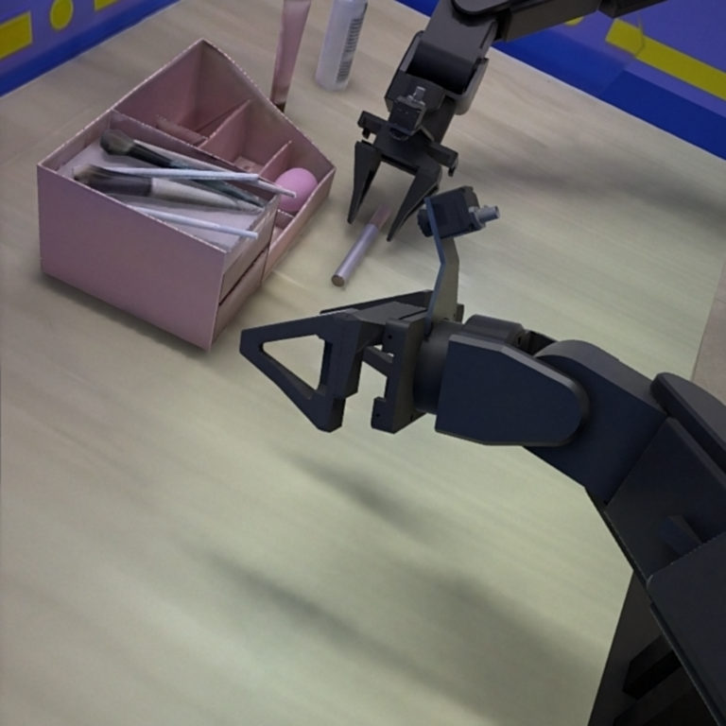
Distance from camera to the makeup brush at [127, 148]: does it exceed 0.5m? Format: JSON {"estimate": true}
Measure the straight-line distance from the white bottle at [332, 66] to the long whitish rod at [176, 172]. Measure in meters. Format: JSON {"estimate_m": 0.393}
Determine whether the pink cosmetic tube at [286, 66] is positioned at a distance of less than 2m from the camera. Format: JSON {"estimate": true}
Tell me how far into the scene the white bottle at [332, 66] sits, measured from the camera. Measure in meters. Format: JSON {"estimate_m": 1.023}
